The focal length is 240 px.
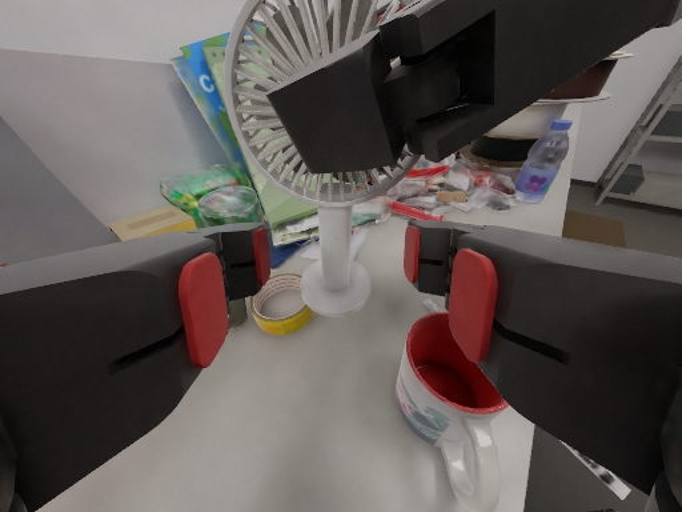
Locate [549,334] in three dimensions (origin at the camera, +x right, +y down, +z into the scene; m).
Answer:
(0.047, 0.018, 0.054)

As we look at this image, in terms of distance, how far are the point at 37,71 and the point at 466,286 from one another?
1.701 feet

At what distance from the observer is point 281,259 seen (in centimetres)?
42.8

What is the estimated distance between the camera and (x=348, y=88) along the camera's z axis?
77 millimetres

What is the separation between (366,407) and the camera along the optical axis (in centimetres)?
24.3

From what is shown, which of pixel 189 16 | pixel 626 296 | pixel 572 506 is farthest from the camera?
pixel 572 506

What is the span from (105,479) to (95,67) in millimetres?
488

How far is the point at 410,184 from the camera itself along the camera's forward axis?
0.53 m

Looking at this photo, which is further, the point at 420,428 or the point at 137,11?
the point at 137,11

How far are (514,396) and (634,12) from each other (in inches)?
4.85

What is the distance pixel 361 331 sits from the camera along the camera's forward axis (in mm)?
310

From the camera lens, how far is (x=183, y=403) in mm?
255

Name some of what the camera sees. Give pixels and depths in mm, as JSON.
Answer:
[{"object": "crumpled whitish packet", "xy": [482, 196], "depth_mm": 554}, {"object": "tape roll", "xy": [296, 320], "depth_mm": 302}, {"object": "clear water bottle", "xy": [544, 164], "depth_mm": 483}]

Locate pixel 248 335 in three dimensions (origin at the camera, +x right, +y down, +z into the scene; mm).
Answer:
(-123, 105, 314)

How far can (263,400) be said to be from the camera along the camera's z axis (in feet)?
0.83

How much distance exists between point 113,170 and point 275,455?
0.46 m

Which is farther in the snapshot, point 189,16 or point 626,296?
point 189,16

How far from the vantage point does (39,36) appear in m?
0.30
